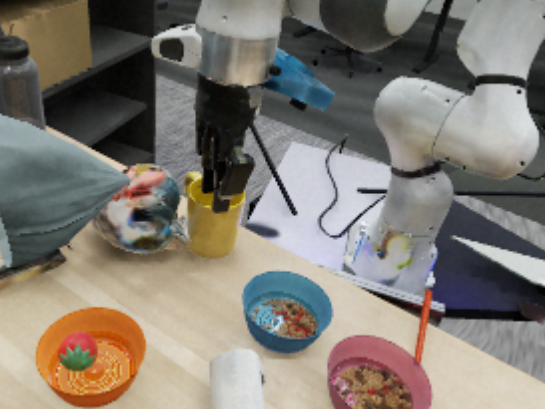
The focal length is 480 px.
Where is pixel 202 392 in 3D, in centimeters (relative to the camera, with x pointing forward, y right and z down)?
(54.7, -8.3, 22.1)

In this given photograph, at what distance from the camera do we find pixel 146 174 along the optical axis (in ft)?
2.22

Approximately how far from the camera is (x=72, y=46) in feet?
5.74

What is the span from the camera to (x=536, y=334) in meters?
2.10

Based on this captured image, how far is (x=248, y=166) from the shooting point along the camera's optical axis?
527 millimetres

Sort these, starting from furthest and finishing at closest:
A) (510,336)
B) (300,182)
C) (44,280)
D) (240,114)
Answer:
1. (510,336)
2. (300,182)
3. (44,280)
4. (240,114)

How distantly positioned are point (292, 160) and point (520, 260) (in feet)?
2.03

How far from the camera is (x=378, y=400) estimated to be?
0.57 metres

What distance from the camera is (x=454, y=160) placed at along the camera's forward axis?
2.613 ft

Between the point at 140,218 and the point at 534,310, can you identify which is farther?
the point at 534,310

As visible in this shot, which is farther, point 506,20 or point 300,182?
point 300,182

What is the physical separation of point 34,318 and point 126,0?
2.02m

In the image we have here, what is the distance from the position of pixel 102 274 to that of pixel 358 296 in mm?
380

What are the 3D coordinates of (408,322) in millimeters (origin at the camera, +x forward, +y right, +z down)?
(704, 192, 170)

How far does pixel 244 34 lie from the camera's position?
46.4 centimetres

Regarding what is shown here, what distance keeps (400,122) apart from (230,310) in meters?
0.42

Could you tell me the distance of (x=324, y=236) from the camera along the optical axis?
1.13m
